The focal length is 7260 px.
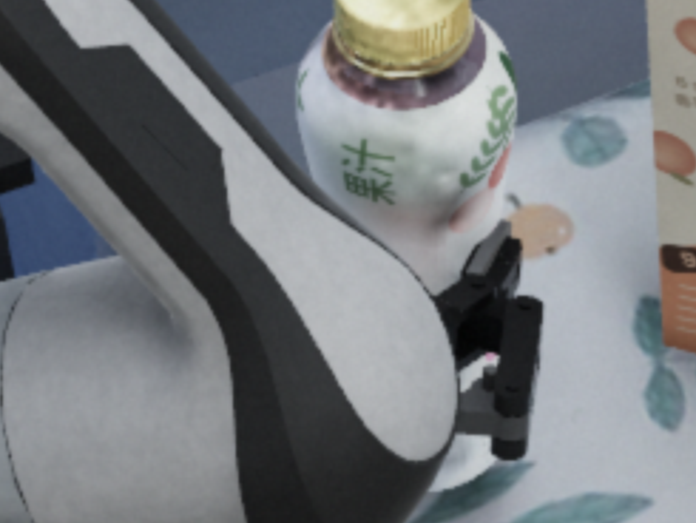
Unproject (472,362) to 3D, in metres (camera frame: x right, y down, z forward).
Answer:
(0.041, 0.033, 2.357)

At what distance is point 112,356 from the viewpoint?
6.851 feet

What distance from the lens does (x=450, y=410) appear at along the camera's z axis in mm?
2105

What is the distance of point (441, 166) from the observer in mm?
2328

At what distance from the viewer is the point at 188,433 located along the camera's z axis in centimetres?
207.5

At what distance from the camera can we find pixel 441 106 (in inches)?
91.36

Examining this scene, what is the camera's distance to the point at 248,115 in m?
2.08

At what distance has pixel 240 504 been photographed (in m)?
2.08

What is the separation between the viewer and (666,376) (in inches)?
98.90

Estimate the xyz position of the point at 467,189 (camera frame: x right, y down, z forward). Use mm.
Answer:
(39, -23, 2343)

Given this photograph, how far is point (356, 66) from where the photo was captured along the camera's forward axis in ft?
7.60

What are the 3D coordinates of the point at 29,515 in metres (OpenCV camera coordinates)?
(-0.092, 0.074, 2.106)
